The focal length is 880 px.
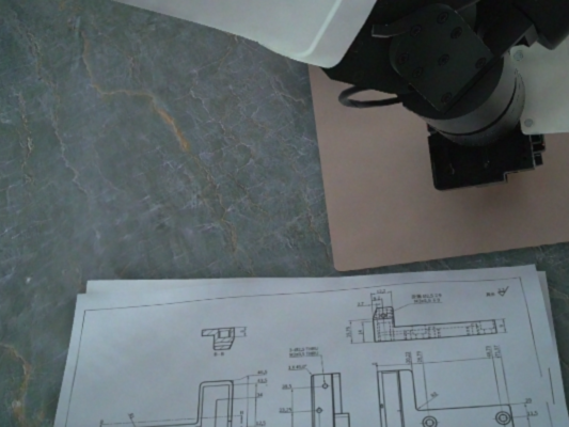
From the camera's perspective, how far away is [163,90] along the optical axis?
0.714 m

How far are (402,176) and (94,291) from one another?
0.225 meters

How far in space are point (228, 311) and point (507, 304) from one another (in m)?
0.172

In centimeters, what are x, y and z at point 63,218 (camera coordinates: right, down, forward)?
(-16.0, 0.3, 63.8)

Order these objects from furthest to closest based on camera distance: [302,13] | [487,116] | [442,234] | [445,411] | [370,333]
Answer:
[442,234] > [370,333] > [445,411] > [487,116] > [302,13]

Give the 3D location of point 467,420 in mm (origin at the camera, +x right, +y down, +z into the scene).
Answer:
(102, 116, 495)

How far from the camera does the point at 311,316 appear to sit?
551 mm

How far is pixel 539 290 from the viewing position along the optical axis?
21.16 inches

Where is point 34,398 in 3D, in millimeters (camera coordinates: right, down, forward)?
(-154, 115, 543)

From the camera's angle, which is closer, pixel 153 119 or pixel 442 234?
pixel 442 234

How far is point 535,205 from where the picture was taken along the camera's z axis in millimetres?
585

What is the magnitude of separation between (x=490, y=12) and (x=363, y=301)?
0.214 meters

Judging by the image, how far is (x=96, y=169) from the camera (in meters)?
0.666

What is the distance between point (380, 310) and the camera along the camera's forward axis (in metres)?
0.546

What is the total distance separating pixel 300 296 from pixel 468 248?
4.44 inches

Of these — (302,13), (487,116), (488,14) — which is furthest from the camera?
(487,116)

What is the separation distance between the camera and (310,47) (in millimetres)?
354

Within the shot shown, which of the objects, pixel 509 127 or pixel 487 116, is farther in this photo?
pixel 509 127

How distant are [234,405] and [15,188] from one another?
0.262 meters

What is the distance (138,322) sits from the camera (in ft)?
1.856

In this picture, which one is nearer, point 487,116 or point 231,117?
point 487,116

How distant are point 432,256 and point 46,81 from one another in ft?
1.213

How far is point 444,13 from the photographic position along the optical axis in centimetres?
36.7
